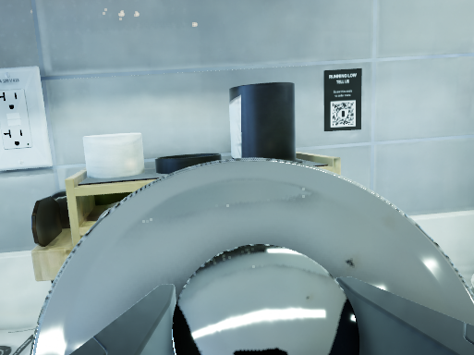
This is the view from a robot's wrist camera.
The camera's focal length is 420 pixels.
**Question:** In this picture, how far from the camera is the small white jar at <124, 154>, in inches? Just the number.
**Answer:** 16.7

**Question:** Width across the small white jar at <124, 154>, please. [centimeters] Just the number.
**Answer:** 6.0

